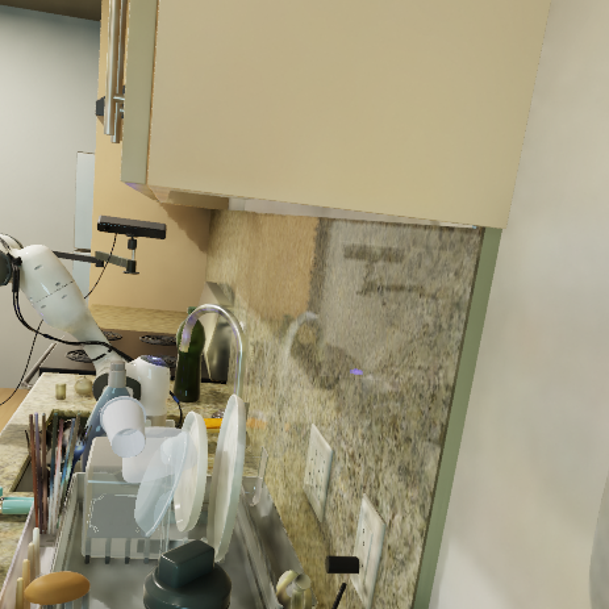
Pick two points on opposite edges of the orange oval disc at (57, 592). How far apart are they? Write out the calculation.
Physical size ≈ 3.9 cm
Edges: (54, 572), (59, 603)
Size in pixels = √((59 - 54)² + (603 - 572)²) = 31 px
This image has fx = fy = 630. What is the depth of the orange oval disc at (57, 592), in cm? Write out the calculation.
Depth = focal length × physical size / size in pixels = 630 × 3.9 / 31 = 79.3 cm
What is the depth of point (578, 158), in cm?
43.8
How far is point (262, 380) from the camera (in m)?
1.503
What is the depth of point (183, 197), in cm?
271.0
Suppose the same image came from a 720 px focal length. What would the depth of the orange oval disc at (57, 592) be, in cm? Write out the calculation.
Depth = focal length × physical size / size in pixels = 720 × 3.9 / 31 = 90.6 cm
